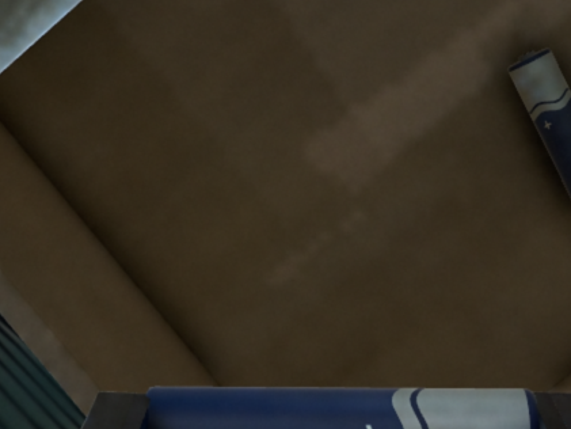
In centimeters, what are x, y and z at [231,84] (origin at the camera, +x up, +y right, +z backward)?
(4.1, -1.7, -39.1)

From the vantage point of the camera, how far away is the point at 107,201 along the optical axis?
1.311ft

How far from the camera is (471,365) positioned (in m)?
0.393

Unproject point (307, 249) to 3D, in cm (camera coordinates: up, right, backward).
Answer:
(-1.1, 0.7, -39.4)

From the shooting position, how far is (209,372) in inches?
15.84

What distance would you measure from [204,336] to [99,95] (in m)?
0.084

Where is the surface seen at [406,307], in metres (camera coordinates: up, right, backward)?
(-0.029, 0.038, -0.393)

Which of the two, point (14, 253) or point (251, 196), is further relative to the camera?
point (251, 196)

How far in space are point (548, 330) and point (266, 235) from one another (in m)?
0.094

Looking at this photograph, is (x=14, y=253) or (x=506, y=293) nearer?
(x=14, y=253)

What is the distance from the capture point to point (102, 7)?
39.2cm

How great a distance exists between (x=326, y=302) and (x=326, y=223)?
2.5 cm

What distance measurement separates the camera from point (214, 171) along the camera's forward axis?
0.395 metres

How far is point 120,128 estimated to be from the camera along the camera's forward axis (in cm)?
39.6

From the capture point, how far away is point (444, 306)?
1.285 ft

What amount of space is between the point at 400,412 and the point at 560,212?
246mm

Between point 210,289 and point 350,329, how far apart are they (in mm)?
47

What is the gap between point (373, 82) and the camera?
0.386 m

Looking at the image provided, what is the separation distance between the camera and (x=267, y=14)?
0.387 metres
